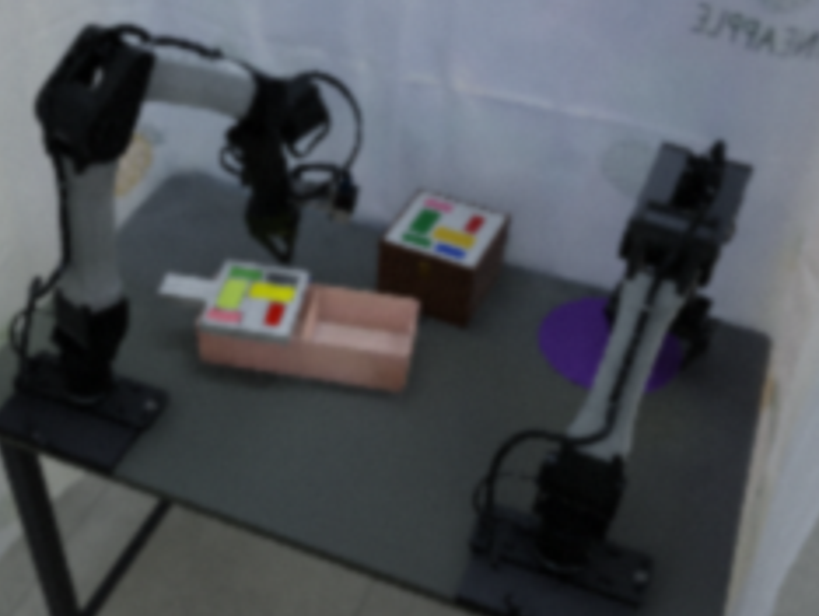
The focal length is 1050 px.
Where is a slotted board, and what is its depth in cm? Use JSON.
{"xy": [253, 323], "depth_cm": 134.2}
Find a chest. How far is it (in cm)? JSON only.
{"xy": [460, 264], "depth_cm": 140.0}
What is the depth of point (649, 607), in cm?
115.3
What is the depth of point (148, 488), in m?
1.263
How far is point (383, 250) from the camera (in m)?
1.444
